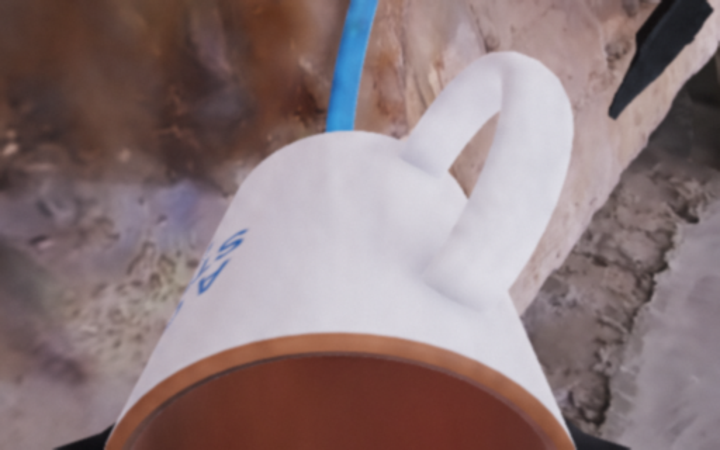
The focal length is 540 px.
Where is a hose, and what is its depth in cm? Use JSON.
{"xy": [352, 73], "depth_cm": 35.6}
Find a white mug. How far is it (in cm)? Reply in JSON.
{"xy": [310, 272], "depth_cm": 8.9}
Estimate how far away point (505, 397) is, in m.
0.078
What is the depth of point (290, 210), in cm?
11.4
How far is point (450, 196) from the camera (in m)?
0.140
